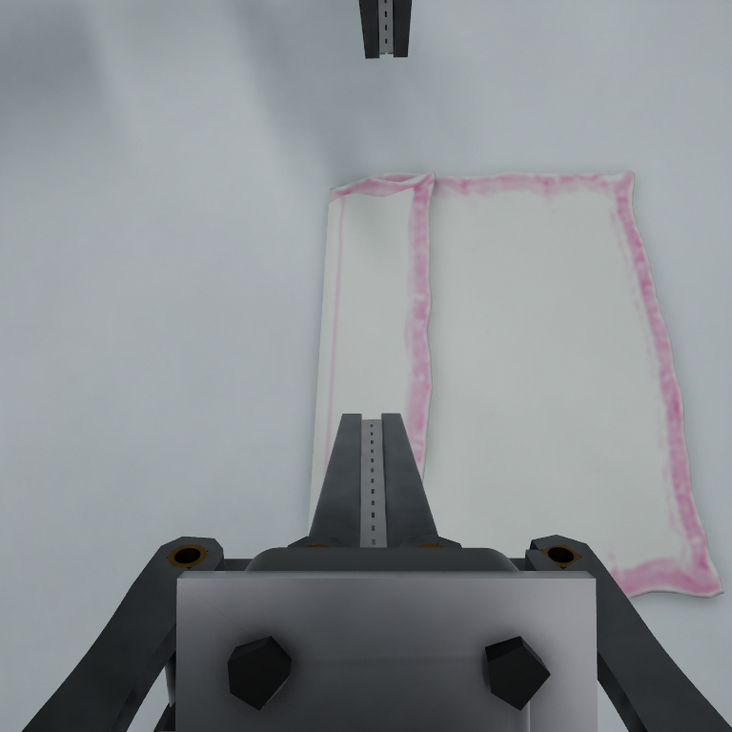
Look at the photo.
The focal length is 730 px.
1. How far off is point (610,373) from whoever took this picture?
~34.1 cm
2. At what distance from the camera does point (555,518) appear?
~31.0 cm
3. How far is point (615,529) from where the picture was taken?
~30.6 cm
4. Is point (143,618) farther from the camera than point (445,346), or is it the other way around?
Point (445,346)
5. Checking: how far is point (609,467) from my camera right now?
~31.9 cm
